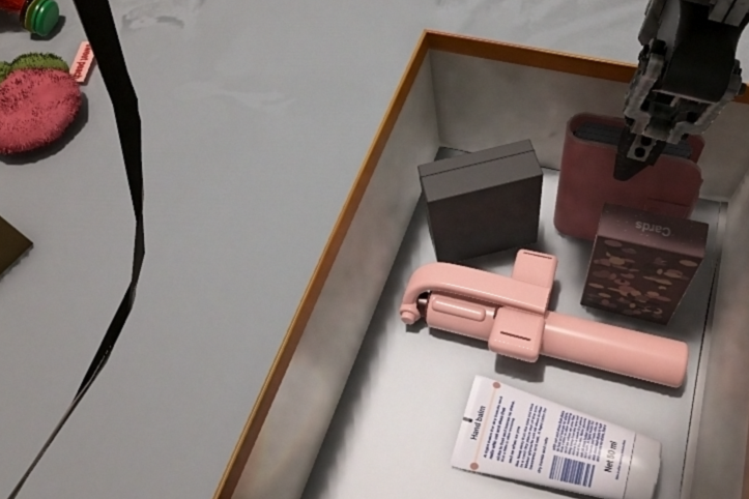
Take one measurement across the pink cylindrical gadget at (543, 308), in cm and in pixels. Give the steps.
True size ≈ 16.7 cm
Opposite edges: (411, 276), (686, 344)
Size in the image = √((686 − 411)² + (344 − 276)²) = 283 px
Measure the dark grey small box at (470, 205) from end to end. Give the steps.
True size ≈ 7.1 cm
Opposite edges: (426, 216), (541, 188)
Size in the image = √((541 − 426)² + (216 − 188)²) = 118 px
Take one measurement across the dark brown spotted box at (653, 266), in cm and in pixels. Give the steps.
True size ≈ 5.5 cm
Opposite edges: (592, 251), (693, 276)
Size in the image = √((693 − 592)² + (276 − 251)²) = 104 px
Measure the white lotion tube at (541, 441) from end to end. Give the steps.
True size ≈ 11.1 cm
Opposite edges: (463, 419), (657, 475)
Size in the image = √((657 − 463)² + (475 − 419)²) = 202 px
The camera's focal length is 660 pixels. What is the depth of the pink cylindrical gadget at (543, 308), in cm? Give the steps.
Depth = focal length × true size ÷ size in the image = 660 × 16.7 ÷ 283 = 38.9 cm
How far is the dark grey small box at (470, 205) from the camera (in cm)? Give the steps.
Depth = focal length × true size ÷ size in the image = 660 × 7.1 ÷ 118 = 39.7 cm
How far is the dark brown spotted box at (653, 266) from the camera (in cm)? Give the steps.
Depth = focal length × true size ÷ size in the image = 660 × 5.5 ÷ 104 = 34.9 cm
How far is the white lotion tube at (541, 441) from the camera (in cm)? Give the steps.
Depth = focal length × true size ÷ size in the image = 660 × 11.1 ÷ 202 = 36.3 cm
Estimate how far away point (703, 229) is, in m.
0.35
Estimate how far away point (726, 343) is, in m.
0.36
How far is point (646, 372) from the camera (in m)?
0.38
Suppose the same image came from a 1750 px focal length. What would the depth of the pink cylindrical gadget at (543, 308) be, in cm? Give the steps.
Depth = focal length × true size ÷ size in the image = 1750 × 16.7 ÷ 283 = 103.3 cm
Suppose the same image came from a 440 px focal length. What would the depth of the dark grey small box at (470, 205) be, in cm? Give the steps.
Depth = focal length × true size ÷ size in the image = 440 × 7.1 ÷ 118 = 26.5 cm
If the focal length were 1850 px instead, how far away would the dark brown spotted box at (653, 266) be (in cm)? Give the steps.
Depth = focal length × true size ÷ size in the image = 1850 × 5.5 ÷ 104 = 97.8 cm
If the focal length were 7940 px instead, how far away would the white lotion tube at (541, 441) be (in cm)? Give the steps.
Depth = focal length × true size ÷ size in the image = 7940 × 11.1 ÷ 202 = 436.3 cm
